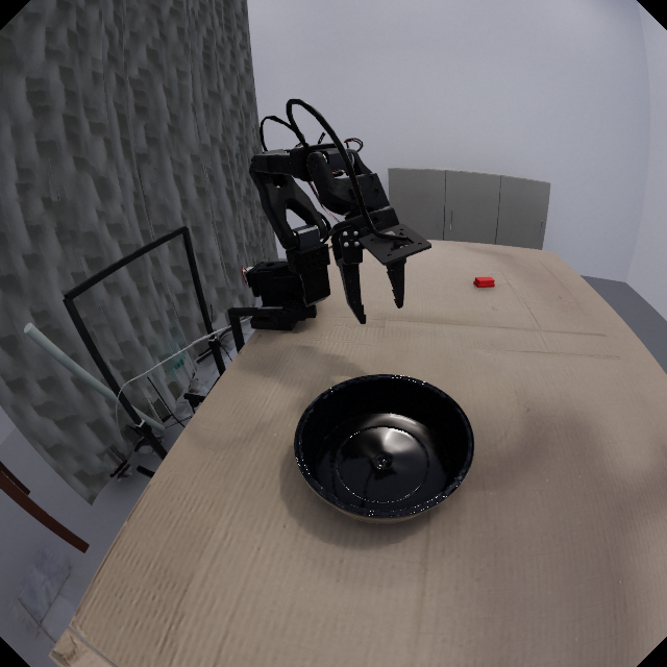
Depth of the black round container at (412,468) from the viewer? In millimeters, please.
245
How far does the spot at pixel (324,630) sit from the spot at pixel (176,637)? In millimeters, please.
108
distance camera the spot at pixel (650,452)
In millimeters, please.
191
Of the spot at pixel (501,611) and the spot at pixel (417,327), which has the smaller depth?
spot at pixel (501,611)
